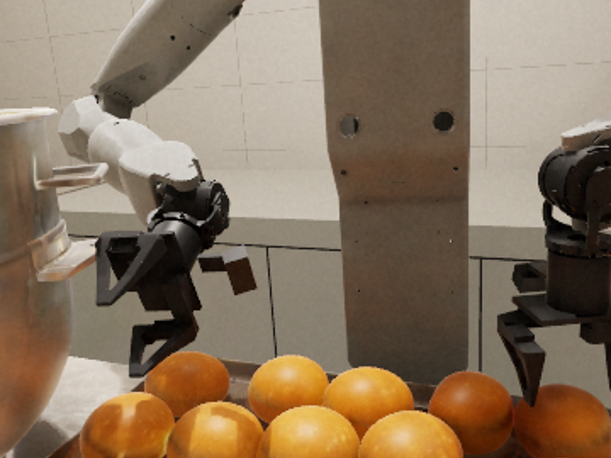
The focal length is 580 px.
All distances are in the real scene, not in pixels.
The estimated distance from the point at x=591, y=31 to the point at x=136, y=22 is one hundred seventy-nine centimetres.
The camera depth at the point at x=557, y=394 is fifty-nine centimetres.
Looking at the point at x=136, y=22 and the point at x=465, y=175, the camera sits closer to the point at x=465, y=175.
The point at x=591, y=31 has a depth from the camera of two hundred eight centimetres.
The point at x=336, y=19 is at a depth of seventy-three centimetres.
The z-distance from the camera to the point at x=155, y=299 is sixty-four centimetres.
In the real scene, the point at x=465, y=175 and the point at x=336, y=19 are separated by twenty-six centimetres, point to point.
